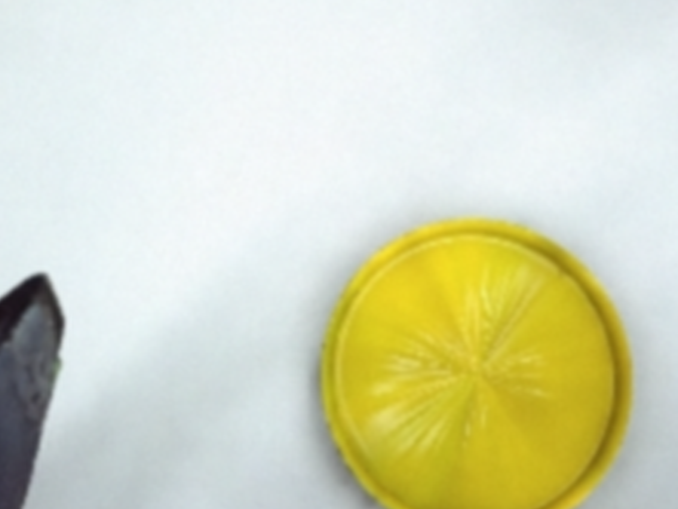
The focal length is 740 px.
Prompt: distance camera the point at (661, 99)
I need it in meters. Digits only.
Response: 0.190

Prompt: What depth does the camera see the point at (38, 53) at, in meters? Digits only.
Response: 0.188

Prompt: In this photo, does the point at (504, 206) lie less than 0.27 m from the point the shot was taken from?
Response: yes

Prompt: how far away is the point at (661, 99) from the point at (504, 206)
I need it in meters. Digits only.
Response: 0.054

